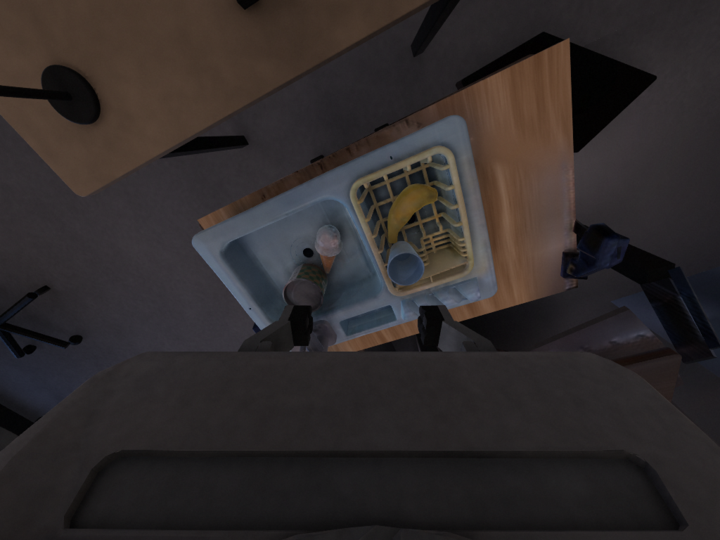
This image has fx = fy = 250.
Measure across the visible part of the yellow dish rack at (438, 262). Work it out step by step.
Actual size ≈ 13.1 cm
Edges: (369, 244), (464, 205)
Apparent size = √((464 - 369)² + (244 - 205)²) = 103 px
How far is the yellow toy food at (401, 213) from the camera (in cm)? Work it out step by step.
Actual size ≈ 8.1 cm
Edges: (387, 229), (428, 185)
Apparent size = √((428 - 387)² + (229 - 185)²) = 60 px
Depth = focal length · actual size / apparent size = 250 · 8.1 / 60 = 33.8 cm
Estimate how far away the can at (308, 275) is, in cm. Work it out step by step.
Actual size ≈ 5.9 cm
Edges: (294, 270), (327, 283)
Apparent size = √((327 - 294)² + (283 - 270)²) = 35 px
Depth = focal length · actual size / apparent size = 250 · 5.9 / 35 = 42.1 cm
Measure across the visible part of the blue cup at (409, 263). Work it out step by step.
Actual size ≈ 4.6 cm
Edges: (388, 263), (423, 263)
Apparent size = 423 - 388 = 35 px
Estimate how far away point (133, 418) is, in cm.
7.5
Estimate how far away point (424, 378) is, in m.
0.088
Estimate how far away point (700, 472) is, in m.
0.063
